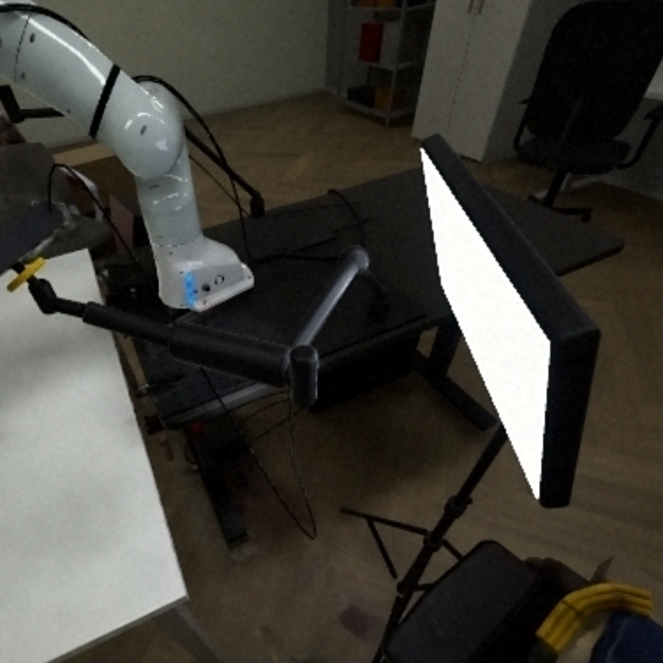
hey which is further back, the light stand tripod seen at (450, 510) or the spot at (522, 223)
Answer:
The spot at (522, 223) is farther.
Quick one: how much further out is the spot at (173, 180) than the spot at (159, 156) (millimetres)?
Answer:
It's 135 millimetres farther away.
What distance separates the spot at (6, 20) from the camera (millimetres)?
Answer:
About 497 millimetres.
